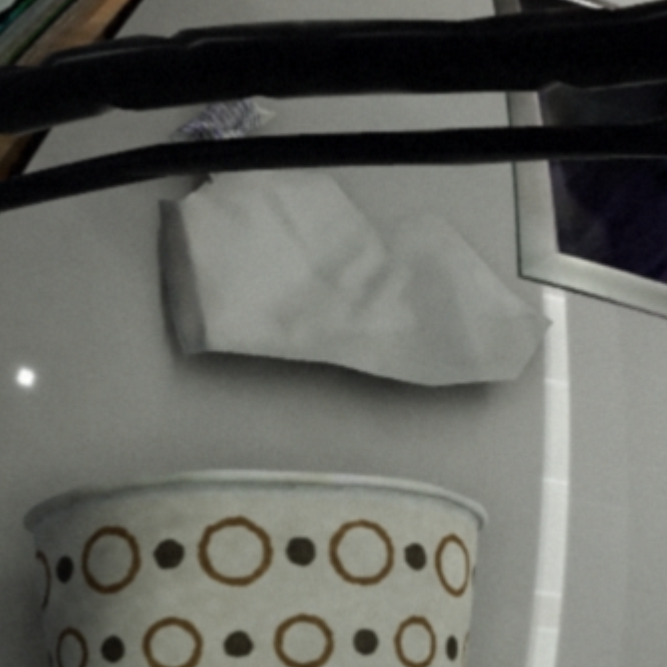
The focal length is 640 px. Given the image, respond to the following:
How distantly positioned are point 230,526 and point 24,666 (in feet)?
0.27

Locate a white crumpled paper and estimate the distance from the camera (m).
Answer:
(274,236), 0.221 m

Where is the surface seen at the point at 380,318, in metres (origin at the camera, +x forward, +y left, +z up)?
(0.205, -0.015, 0.005)

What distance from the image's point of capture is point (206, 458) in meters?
0.18

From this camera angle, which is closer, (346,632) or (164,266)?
(346,632)

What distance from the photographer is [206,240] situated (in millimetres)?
211

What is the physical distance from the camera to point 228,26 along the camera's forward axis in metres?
0.07

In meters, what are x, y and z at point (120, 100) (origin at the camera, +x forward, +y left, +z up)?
(0.074, 0.026, 0.030)

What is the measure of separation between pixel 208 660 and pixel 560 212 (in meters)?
0.61

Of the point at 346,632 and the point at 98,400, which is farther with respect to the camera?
the point at 98,400

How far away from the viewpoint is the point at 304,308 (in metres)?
0.20

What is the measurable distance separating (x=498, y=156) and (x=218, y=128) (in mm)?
182

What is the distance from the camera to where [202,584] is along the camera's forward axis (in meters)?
0.11

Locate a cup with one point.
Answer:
(328, 632)

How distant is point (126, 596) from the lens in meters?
0.11

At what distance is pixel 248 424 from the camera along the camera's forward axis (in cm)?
19.0

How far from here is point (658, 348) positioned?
229 millimetres

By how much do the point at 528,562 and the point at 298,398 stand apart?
0.287 ft
